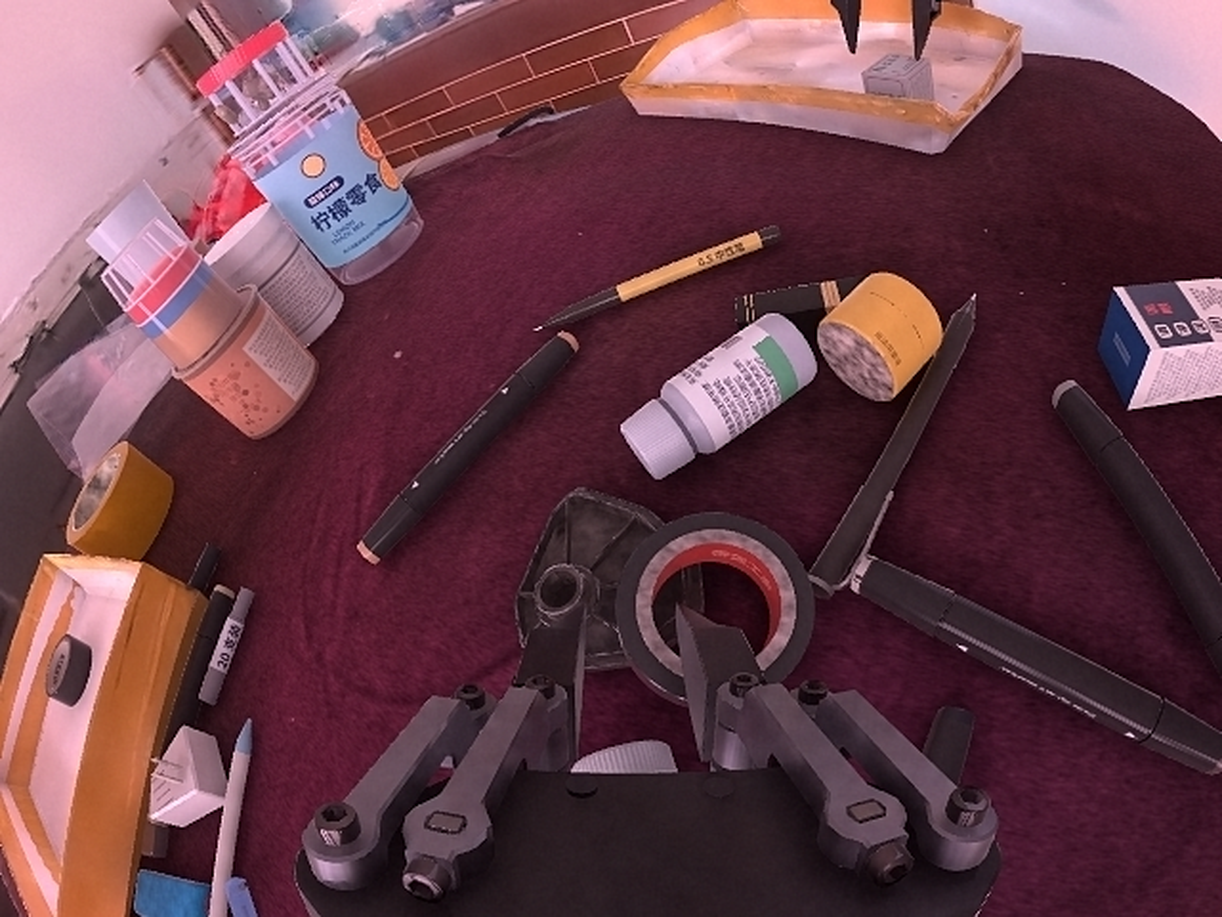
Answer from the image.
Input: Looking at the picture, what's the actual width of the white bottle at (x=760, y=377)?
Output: 32 millimetres.
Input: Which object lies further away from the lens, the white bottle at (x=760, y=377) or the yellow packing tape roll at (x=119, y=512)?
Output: The yellow packing tape roll.
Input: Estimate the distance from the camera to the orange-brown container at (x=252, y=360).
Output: 356 millimetres.
